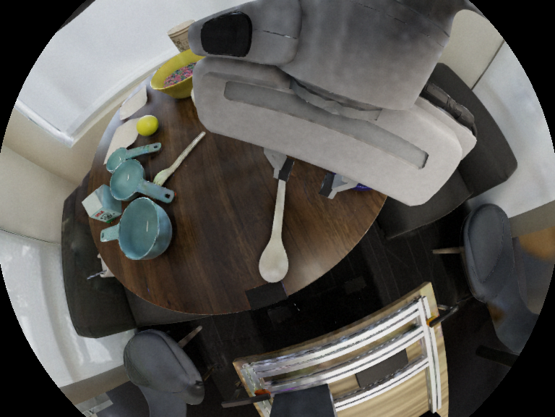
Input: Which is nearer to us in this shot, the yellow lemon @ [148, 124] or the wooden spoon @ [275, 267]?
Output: The wooden spoon
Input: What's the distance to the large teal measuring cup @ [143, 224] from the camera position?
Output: 10.8 in
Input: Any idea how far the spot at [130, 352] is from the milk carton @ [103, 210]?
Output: 48.5 in
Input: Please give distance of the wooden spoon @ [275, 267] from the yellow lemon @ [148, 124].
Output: 14.5 in
